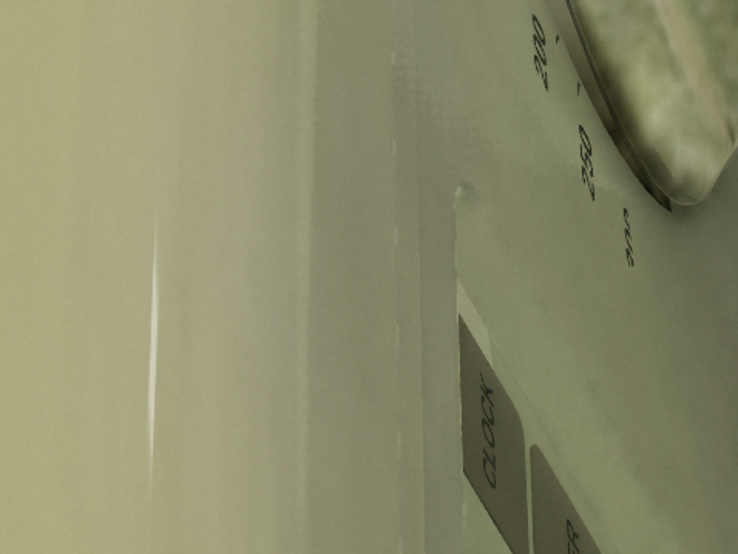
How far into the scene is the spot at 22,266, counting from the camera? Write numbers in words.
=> Fifteen inches
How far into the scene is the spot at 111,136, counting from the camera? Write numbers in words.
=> Sixteen inches
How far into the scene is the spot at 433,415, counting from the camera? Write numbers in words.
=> Seventeen inches
